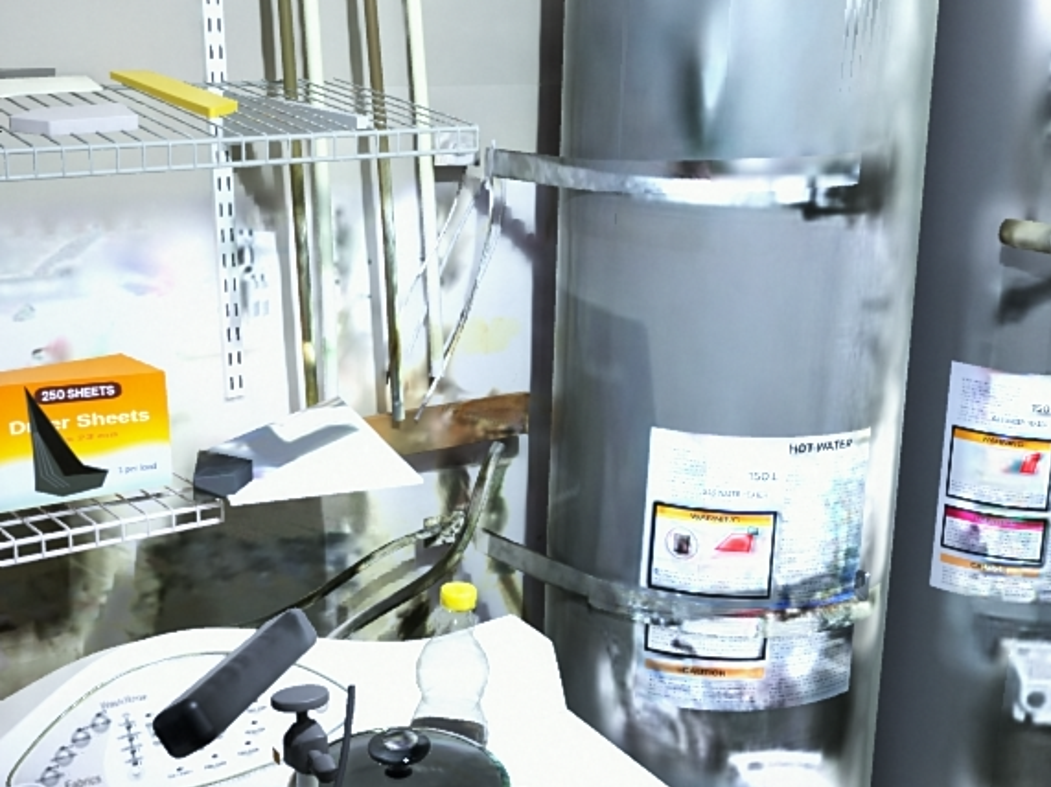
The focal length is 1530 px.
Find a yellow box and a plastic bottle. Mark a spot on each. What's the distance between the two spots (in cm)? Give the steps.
Yellow box: pixel (63, 418), depth ≈ 150.9 cm
Plastic bottle: pixel (461, 694), depth ≈ 157.4 cm
Difference across the image ≈ 47.6 cm
Depth difference = 157.4 - 150.9 = 6.5 cm
Total distance = sqrt(difference across the image^2 + depth difference^2) = sqrt(47.6^2 + 6.5^2) = 48.0 cm
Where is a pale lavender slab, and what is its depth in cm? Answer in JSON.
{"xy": [122, 120], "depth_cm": 149.2}
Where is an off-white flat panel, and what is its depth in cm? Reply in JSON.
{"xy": [72, 85], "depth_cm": 168.3}
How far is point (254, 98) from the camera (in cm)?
179.1
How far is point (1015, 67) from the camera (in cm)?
213.6
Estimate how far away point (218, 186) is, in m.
1.887
